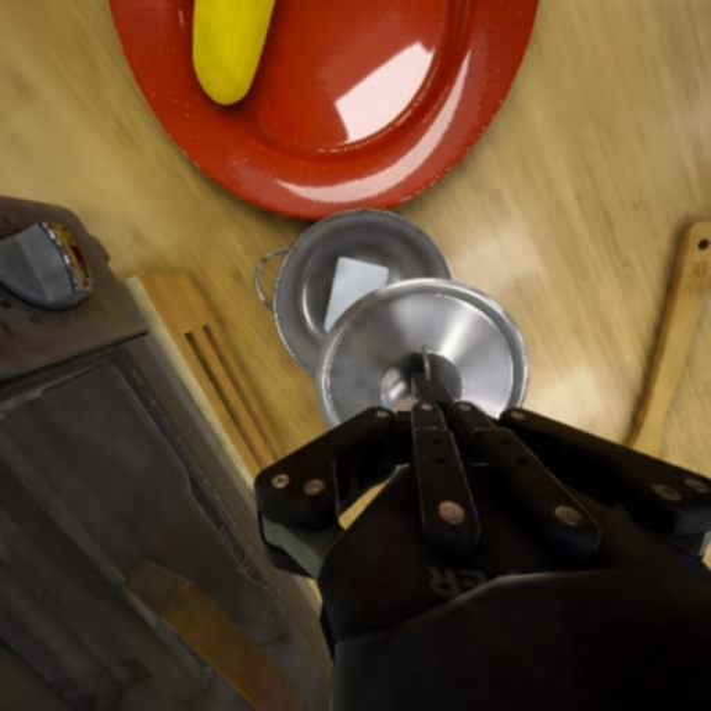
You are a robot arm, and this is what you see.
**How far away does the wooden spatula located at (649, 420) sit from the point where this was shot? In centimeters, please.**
Depth: 27.7 cm.

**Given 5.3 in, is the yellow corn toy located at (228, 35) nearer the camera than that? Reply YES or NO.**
NO

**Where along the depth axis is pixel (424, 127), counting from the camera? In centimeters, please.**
21.1 cm or so.

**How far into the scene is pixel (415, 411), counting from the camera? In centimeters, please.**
12.2 cm, roughly.

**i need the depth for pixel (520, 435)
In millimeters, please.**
I'd say 113 mm.

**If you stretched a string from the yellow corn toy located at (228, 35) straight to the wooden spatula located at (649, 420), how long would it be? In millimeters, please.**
It comes to 421 mm.

